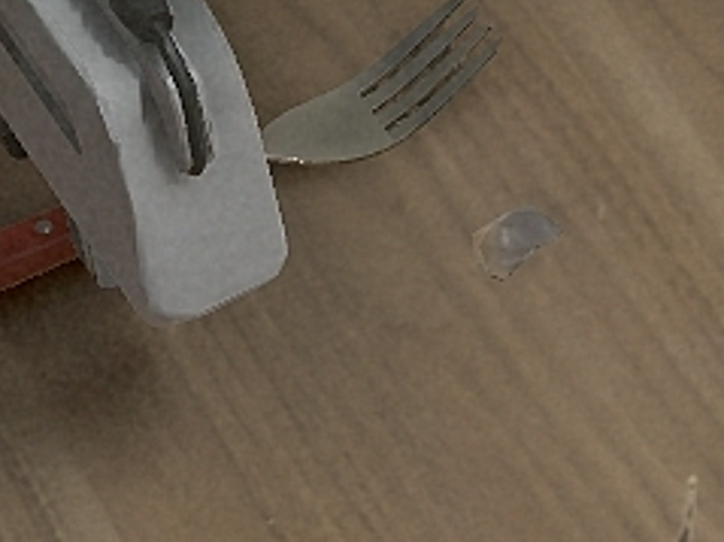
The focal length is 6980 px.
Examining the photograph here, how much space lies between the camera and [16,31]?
1.573 m

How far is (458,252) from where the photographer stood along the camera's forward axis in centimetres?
167.8

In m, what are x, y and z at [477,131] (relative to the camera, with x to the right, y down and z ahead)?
(0.028, -0.034, 1.706)

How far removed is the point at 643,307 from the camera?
1.660 m

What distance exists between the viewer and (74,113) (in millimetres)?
1552

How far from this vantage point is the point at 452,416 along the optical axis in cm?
164.2

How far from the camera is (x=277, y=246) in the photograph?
1571 millimetres

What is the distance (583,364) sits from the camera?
1649 mm

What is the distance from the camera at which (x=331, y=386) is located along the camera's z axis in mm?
1652

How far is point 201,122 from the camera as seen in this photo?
152.9cm
